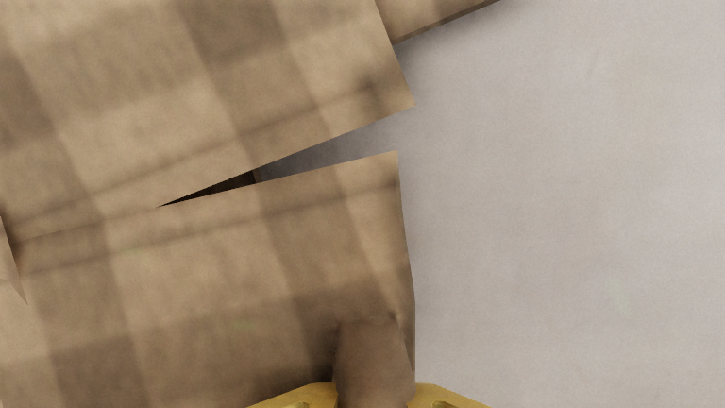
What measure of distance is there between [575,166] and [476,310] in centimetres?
4.5

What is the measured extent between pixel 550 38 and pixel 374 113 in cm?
4.3

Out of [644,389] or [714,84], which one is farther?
[644,389]

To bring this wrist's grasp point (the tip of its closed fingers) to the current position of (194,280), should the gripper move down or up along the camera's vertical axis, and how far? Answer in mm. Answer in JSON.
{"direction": "up", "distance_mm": 21}

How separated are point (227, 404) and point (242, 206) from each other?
34 millimetres

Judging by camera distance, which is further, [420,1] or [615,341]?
[615,341]

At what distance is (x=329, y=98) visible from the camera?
0.305 ft

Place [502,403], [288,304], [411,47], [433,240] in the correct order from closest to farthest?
1. [288,304]
2. [411,47]
3. [433,240]
4. [502,403]

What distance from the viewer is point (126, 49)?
8.8cm

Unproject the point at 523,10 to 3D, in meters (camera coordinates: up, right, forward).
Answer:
(0.038, 0.032, 0.109)

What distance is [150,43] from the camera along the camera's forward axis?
89 mm

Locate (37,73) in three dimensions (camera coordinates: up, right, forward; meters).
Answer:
(0.021, -0.052, 0.087)

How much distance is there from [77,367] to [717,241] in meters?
0.14

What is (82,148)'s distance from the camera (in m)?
0.09

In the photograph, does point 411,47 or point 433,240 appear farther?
point 433,240

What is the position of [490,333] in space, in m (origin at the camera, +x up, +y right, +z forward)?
(-0.034, 0.034, 0.145)

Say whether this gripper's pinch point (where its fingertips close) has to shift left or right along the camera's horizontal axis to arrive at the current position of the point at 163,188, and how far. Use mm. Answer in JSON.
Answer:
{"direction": "left", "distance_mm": 36}

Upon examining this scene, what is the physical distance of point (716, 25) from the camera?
0.11 meters

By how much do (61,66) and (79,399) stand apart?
55mm

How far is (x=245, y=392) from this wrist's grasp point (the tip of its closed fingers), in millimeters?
22

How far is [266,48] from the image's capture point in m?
0.09

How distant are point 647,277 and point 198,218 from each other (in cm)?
10.8

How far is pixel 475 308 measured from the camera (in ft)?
0.46

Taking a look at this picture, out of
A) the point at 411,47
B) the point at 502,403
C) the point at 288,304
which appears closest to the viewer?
the point at 288,304

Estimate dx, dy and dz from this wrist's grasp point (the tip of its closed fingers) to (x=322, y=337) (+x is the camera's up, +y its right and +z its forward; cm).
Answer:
(1.2, -0.8, 0.0)

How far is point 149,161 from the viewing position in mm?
92

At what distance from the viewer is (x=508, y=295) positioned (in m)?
0.14
